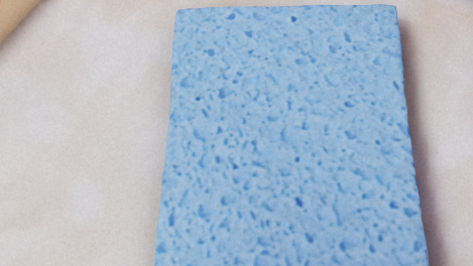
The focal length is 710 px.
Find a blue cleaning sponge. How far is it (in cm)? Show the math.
Location: (337, 217)
Edge pixels: (161, 184), (415, 176)
Span in the image = √((415 − 161)² + (184 − 176)²) = 254 px
Real span ≈ 7.2 cm
Depth = focal length × real span / span in the image = 710 × 7.2 / 254 = 20.1 cm
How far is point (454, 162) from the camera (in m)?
0.224
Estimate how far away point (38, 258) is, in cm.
20.6
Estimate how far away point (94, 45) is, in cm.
24.8
